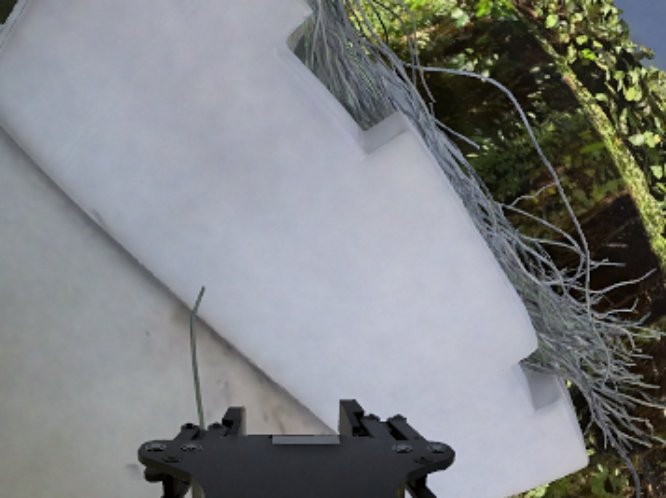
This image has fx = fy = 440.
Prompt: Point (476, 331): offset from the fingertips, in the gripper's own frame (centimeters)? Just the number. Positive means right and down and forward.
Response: [13.8, -2.4, 11.5]

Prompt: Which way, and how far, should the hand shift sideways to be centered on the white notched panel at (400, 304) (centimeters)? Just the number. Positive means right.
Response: 7.7

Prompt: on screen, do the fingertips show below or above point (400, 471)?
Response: Above.

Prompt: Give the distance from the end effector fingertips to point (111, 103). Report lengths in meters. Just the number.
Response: 0.207

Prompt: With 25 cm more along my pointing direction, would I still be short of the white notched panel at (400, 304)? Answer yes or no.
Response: No.

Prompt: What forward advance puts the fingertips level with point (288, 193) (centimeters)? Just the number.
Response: 7.2

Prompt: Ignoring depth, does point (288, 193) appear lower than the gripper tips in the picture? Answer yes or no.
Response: No.

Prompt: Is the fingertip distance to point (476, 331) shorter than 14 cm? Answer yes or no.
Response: No.

